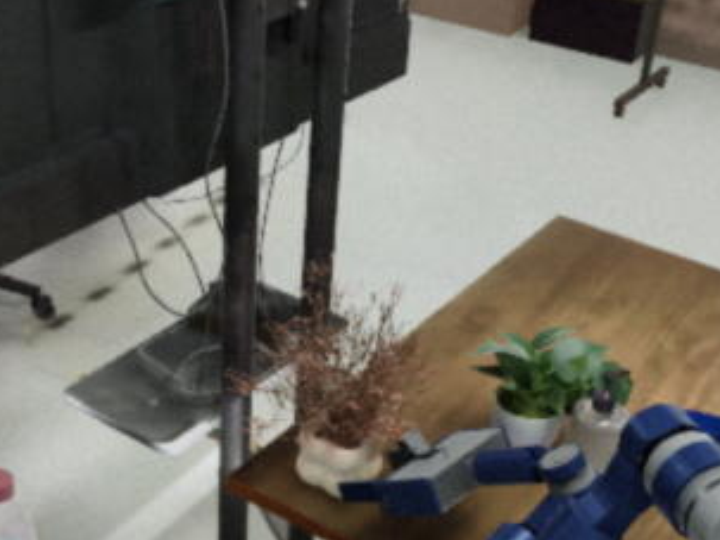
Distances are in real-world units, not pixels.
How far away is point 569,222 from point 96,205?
3.391 ft

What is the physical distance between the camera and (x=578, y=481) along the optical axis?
135.8cm

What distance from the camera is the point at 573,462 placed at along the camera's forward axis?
4.443 feet

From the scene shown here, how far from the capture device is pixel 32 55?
4.904 feet

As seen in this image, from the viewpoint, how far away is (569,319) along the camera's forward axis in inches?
80.76

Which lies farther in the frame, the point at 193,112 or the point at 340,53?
the point at 340,53

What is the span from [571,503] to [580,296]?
0.981 m

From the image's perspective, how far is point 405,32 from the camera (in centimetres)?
220.9

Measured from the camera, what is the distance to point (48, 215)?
5.154 feet

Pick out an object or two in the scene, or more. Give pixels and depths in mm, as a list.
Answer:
- potted green plant (521, 415): 1663 mm

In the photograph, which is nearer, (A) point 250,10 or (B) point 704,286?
(A) point 250,10

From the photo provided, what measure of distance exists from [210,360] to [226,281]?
0.994 ft

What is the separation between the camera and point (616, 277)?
219.2 centimetres

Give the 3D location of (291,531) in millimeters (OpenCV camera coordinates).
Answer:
(-126, 480, 2280)

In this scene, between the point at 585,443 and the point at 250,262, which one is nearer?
the point at 585,443

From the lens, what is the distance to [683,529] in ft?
3.513

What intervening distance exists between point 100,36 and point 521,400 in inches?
28.77

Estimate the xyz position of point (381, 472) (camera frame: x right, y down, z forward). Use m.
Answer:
(0.029, 0.270, 1.663)
